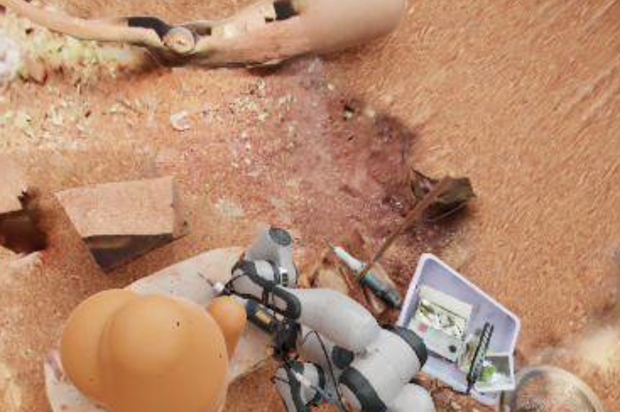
teleop here, will the reddish-brown block at (103, 225) fit between the pads at 0.2 meters open?
No.
Report the depth value at the brown pole. Reply in plain English.
The camera is separated from the brown pole by 1.80 meters.
